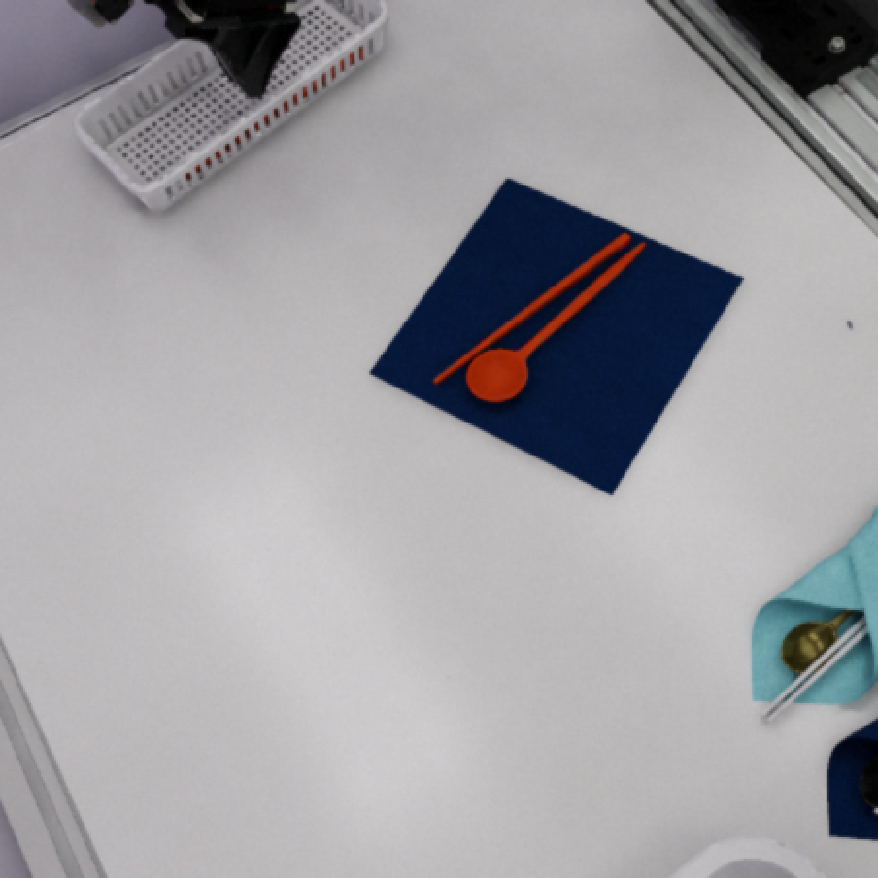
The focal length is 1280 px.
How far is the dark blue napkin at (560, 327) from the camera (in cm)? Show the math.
True size: about 19.8 cm
Edge pixels: (443, 268), (677, 387)
Size in pixels = sqrt((677 - 443)^2 + (387 - 268)^2) = 263 px
Distance from the camera = focal length * true size / size in pixels = 1280 * 19.8 / 263 = 96.4 cm
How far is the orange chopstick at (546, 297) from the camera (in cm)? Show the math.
True size: about 18.7 cm
Edge pixels: (434, 382), (629, 236)
Size in pixels = sqrt((629 - 434)^2 + (382 - 236)^2) = 244 px
Distance from the camera = focal length * true size / size in pixels = 1280 * 18.7 / 244 = 98.1 cm
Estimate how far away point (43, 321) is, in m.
1.002
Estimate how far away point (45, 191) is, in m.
1.059
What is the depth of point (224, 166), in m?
1.046
